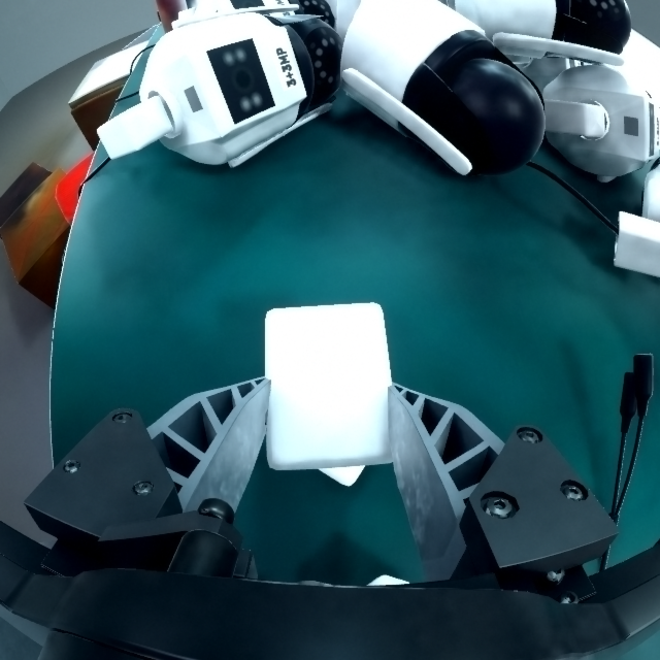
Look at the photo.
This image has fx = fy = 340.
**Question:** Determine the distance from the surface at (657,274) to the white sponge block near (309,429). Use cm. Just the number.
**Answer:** 27

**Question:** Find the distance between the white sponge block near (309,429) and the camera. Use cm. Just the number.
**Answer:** 10

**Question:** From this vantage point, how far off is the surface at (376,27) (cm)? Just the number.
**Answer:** 16

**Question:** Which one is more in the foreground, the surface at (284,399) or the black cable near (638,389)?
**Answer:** surface at (284,399)

